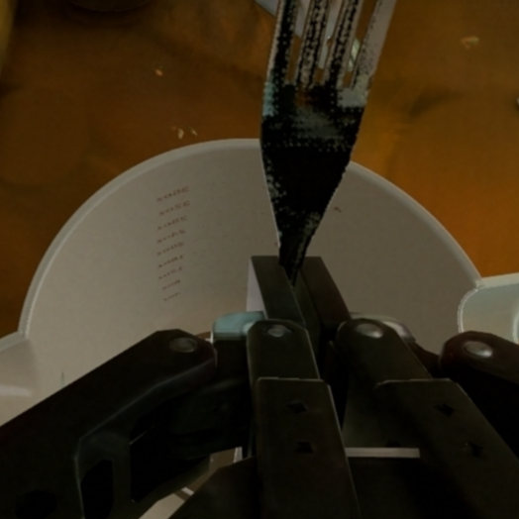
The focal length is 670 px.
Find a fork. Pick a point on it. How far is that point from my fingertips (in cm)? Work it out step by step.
Where the fingertips would meet: pixel (282, 293), depth: about 17.2 cm
Fork: pixel (299, 191), depth: about 15.2 cm
Forward = object depth - fingertip depth = 15.2 - 17.2 = -2.0 cm
Right of the fingertips: about 0.0 cm
Down from the fingertips: about -2.3 cm
Distance = sqrt(forward^2 + right^2 + down^2) = sqrt((-2.0)^2 + 0.0^2 + (-2.3)^2) = 3.0 cm
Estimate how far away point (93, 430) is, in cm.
10.1
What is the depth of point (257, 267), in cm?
16.0
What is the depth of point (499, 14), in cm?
35.2
